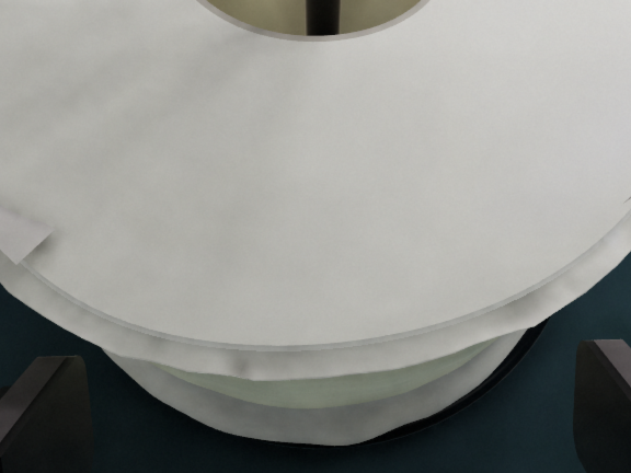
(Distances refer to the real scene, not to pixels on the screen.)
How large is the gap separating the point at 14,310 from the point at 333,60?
0.13 meters

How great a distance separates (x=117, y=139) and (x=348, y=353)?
0.138 feet

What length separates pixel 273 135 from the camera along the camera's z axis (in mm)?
115

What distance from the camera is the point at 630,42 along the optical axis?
4.78 inches

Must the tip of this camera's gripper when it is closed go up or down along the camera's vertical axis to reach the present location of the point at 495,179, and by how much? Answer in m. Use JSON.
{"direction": "up", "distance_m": 0.035}

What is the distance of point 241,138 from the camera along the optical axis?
0.376 ft

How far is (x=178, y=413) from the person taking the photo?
0.20 meters

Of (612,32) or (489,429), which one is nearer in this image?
(612,32)

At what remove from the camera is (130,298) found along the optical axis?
11.0 centimetres

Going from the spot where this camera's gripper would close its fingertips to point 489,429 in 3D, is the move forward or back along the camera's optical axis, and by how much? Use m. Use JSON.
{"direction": "forward", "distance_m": 0.046}

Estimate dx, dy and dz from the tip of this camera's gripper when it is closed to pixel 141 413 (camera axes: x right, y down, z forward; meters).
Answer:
(-0.045, 0.016, 0.051)

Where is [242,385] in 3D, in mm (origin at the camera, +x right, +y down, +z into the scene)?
(-14, 29, 163)

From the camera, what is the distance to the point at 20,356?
21.2 cm

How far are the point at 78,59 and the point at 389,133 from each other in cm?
4.4

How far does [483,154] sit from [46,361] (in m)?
0.08

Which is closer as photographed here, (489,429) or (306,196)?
(306,196)

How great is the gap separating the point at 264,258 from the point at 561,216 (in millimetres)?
40

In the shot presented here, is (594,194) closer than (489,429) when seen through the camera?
Yes

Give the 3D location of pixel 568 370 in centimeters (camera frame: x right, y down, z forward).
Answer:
(6.2, 3.3, 20.5)

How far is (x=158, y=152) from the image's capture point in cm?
11.4

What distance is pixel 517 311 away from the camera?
0.11 m

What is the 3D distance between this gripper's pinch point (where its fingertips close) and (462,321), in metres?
0.05

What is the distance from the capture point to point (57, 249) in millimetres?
112

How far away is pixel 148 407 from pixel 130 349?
10.1 cm

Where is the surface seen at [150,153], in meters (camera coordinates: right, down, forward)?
(-0.022, -0.011, 0.114)
